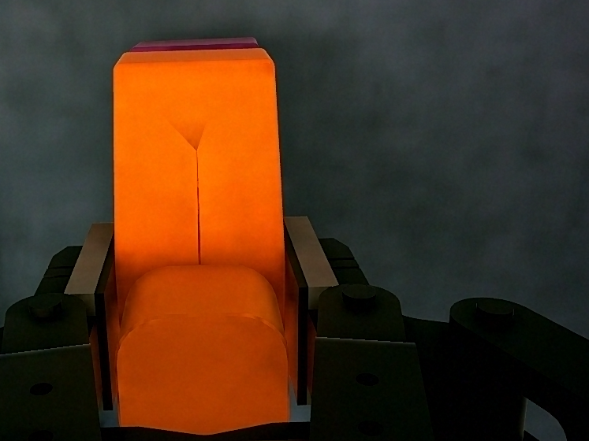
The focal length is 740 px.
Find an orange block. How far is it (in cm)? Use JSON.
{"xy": [199, 313], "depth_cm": 11.6}
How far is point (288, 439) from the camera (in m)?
0.083
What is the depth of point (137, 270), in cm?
13.4
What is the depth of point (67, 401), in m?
0.080
